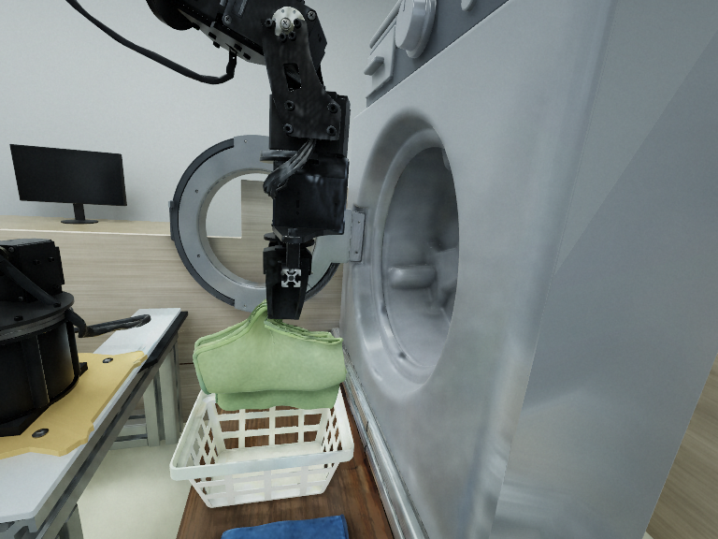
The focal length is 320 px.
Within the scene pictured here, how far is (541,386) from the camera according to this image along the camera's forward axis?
0.523 feet

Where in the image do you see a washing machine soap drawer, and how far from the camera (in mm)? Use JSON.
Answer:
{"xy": [374, 71], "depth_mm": 381}

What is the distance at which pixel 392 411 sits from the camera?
0.965ft

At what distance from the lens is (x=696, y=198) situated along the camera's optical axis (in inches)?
5.99

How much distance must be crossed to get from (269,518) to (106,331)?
21.9cm

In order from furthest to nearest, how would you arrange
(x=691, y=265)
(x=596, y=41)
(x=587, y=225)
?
(x=691, y=265), (x=587, y=225), (x=596, y=41)

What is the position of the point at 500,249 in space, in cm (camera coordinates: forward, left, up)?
(15.6, -7.0, 1.0)

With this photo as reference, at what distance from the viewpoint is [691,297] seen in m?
0.170

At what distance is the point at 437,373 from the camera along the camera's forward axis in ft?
0.706

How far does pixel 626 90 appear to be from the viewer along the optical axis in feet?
0.415

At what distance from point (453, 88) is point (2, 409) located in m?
0.382

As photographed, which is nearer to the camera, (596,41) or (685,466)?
(596,41)

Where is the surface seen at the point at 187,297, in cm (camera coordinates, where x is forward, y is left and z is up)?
(48.2, 26.0, -4.2)

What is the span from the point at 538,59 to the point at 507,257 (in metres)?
0.085

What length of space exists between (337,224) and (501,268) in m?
0.101

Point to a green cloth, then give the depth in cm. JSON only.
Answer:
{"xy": [265, 367], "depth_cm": 23.2}

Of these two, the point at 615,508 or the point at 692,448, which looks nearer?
the point at 615,508

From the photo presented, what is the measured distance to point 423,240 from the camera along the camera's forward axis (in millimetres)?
442

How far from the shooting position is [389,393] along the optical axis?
30.5cm

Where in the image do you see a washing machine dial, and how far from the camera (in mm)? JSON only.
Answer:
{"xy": [416, 19], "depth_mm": 252}

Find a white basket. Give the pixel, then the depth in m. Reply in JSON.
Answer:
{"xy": [265, 477], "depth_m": 0.265}
